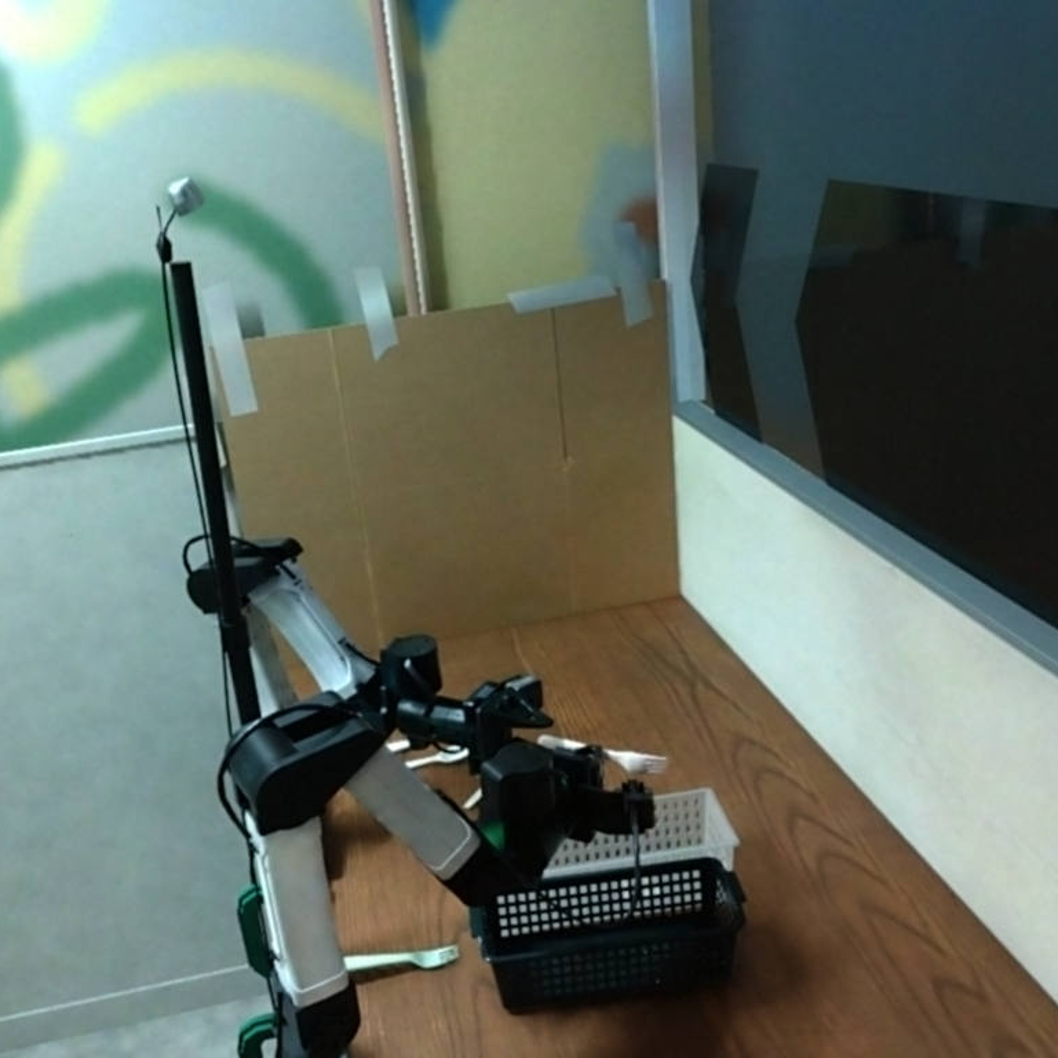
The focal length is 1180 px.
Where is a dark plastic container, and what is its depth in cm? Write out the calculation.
Position in the image: (631, 967)
Edge pixels: (479, 950), (744, 914)
Span in the image = √((744 − 479)² + (950 − 914)²) = 267 px
True span ≈ 29.5 cm
Depth = focal length × true span ÷ span in the image = 1180 × 29.5 ÷ 267 = 130.4 cm
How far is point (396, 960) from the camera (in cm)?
138.5
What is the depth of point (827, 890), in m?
1.443
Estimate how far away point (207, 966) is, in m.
2.387
